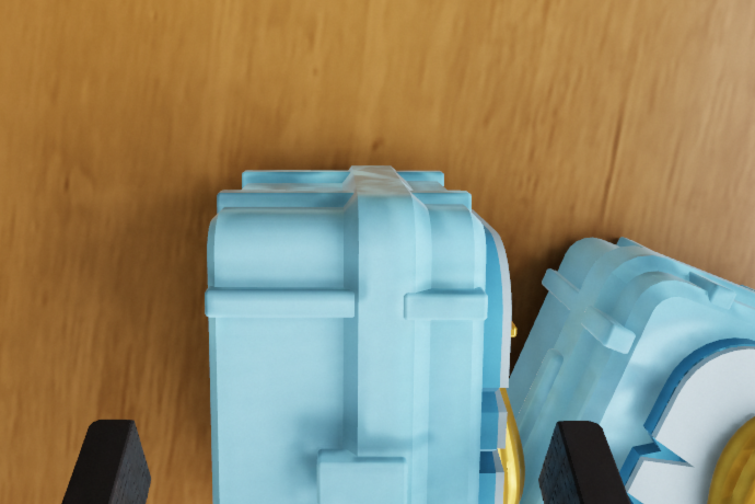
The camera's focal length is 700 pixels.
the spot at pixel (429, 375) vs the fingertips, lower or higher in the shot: Higher.
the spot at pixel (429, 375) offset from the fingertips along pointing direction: 1 cm.
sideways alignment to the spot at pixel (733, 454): Right: 7 cm.
